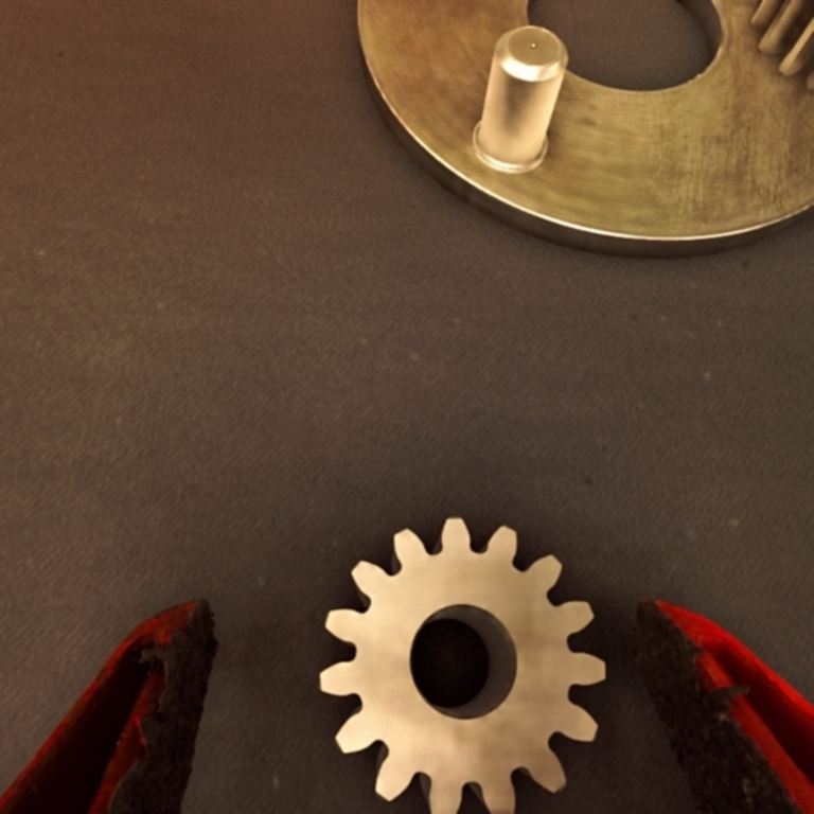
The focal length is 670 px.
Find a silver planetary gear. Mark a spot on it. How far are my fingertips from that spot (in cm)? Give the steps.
Where the fingertips would meet: pixel (431, 639), depth ≈ 10.0 cm
Silver planetary gear: pixel (534, 703), depth ≈ 9.6 cm
Forward = object depth − fingertip depth = 9.6 − 10.0 = -0.4 cm
Right of the fingertips ≈ 1.5 cm
Down from the fingertips ≈ 0.8 cm
Straight-line distance = √(forward² + right² + down²) = √((-0.4)² + 1.5² + 0.8²) = 1.7 cm
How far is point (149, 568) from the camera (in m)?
0.125
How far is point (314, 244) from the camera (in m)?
0.153
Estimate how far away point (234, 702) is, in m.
0.117
